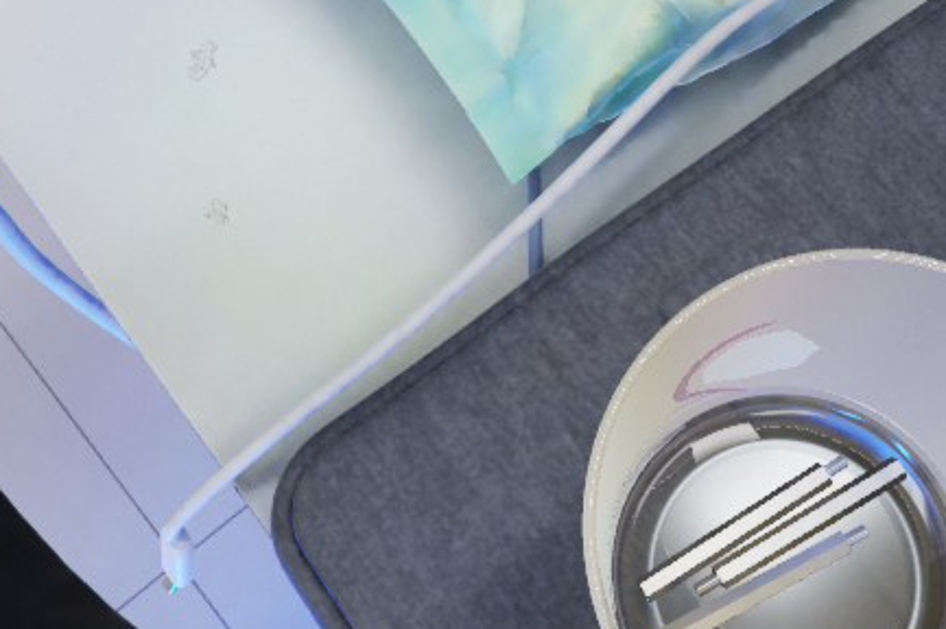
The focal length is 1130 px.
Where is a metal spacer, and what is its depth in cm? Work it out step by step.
Position in the image: (761, 520)
Opposite edges: (642, 591), (845, 460)
Apparent size = √((845 - 642)² + (591 - 460)²) = 242 px
True size ≈ 5.0 cm
Depth = focal length × true size / apparent size = 1130 × 5.0 / 242 = 23.3 cm
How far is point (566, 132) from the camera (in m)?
0.252
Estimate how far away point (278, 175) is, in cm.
28.6
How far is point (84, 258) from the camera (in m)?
0.279
